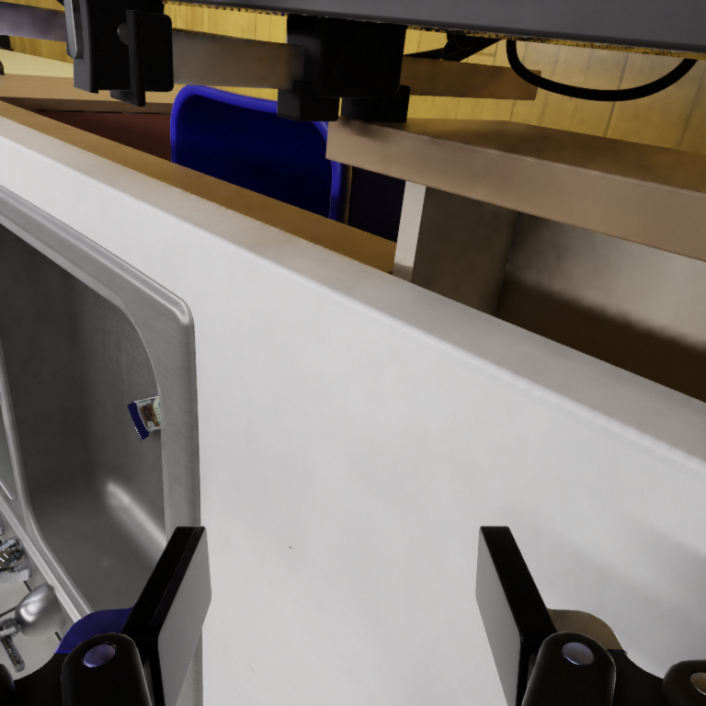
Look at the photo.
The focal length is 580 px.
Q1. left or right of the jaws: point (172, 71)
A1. The answer is left.

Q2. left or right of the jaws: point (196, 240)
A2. The answer is left.

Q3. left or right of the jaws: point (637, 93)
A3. The answer is right.

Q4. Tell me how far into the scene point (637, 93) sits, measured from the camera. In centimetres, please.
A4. About 26.7cm from the camera.

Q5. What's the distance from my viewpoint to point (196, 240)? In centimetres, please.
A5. Roughly 28.5cm from the viewpoint.

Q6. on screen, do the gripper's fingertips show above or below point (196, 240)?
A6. In the picture, the gripper's fingertips are below point (196, 240).

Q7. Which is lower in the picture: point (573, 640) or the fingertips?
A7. Point (573, 640) is lower in the picture.

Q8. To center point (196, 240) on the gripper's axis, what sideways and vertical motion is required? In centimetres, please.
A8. It's 7.4cm to the left and 6.4cm up.

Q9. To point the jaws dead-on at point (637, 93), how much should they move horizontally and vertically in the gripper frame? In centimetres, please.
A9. It's 13.3cm to the right and 13.1cm up.

